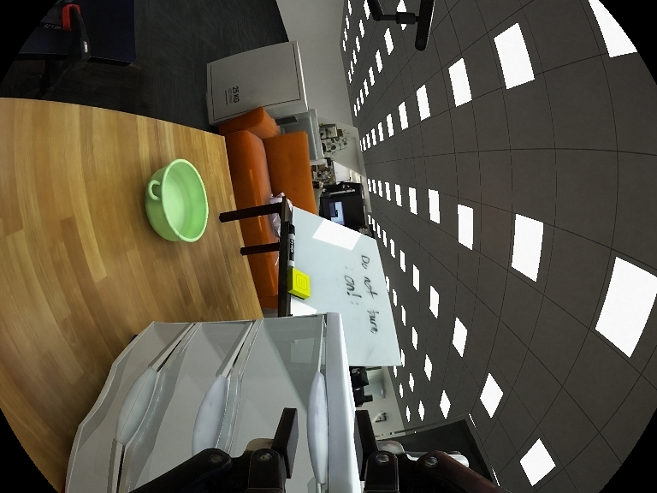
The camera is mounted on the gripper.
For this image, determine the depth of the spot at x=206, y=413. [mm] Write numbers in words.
One hundred thirty-eight millimetres
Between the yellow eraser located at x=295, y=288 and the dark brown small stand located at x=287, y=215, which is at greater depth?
The dark brown small stand
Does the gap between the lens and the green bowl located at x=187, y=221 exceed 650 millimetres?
No
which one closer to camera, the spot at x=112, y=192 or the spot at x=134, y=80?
The spot at x=112, y=192
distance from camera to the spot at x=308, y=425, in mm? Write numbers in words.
One hundred twenty-six millimetres
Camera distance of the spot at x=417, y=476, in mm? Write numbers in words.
Sixty-four millimetres
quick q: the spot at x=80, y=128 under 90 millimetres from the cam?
No
